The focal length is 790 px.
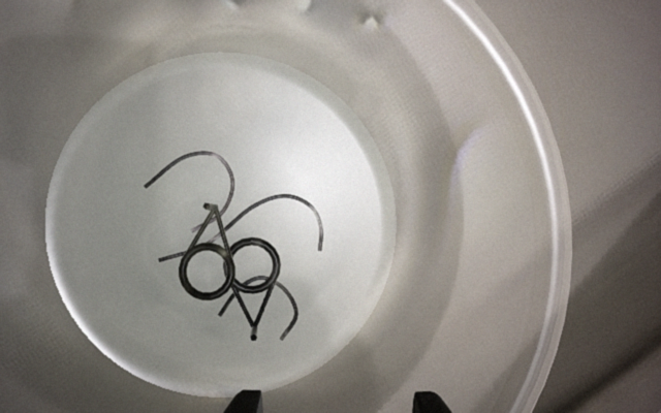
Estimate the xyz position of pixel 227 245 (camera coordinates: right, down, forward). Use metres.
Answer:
(-0.022, 0.008, 0.168)

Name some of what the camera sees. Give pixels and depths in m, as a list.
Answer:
- black hardware [198, 247]: 0.168 m

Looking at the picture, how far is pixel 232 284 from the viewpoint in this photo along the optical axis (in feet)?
0.56

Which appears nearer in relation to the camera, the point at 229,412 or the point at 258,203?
the point at 229,412

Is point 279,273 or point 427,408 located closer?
point 427,408

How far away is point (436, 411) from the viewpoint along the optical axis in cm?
10.0

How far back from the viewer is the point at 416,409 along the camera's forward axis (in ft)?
0.34

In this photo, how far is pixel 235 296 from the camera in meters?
0.17

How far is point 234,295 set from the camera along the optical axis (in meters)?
0.17

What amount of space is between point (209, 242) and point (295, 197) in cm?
2.1

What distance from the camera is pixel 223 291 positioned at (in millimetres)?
167

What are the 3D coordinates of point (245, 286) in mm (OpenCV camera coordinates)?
(-18, 17, 171)

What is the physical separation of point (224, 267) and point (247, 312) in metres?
0.01

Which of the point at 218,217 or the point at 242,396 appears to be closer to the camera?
the point at 242,396

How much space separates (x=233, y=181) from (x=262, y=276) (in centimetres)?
2.2

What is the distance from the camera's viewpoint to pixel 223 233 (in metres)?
0.17

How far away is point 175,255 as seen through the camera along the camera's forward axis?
171 mm
